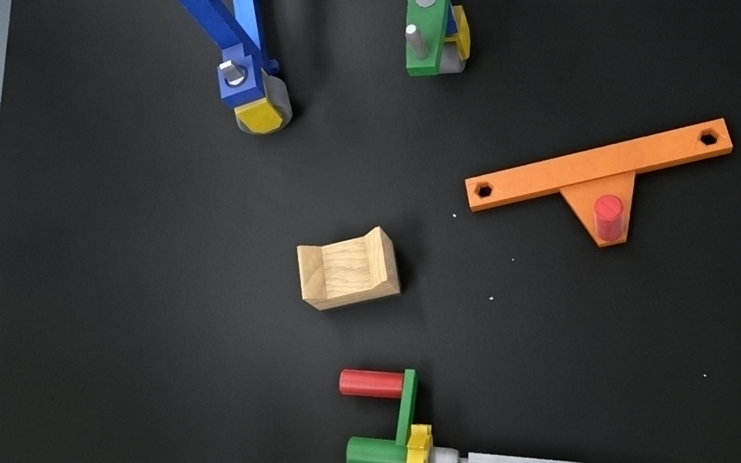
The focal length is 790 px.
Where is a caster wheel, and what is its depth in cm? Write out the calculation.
Location: (269, 108)
Opposite edges: (249, 133), (283, 82)
Size in pixels = √((283 − 249)² + (133 − 82)²) = 61 px
True size ≈ 4.5 cm
Distance = focal length × true size ÷ size in pixels = 790 × 4.5 ÷ 61 = 58.3 cm
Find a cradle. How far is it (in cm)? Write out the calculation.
Location: (340, 279)
Opposite edges: (301, 280), (396, 259)
Size in pixels = √((396 − 301)² + (280 − 259)²) = 97 px
True size ≈ 6.4 cm
Distance = focal length × true size ÷ size in pixels = 790 × 6.4 ÷ 97 = 52.1 cm
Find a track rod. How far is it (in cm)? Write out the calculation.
Location: (589, 193)
Opposite edges: (594, 149), (617, 243)
Size in pixels = √((617 − 594)² + (243 − 149)²) = 97 px
True size ≈ 6.3 cm
Distance = focal length × true size ÷ size in pixels = 790 × 6.3 ÷ 97 = 51.3 cm
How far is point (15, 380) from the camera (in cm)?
58.1
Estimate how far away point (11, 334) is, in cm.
59.6
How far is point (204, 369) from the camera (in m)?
0.540
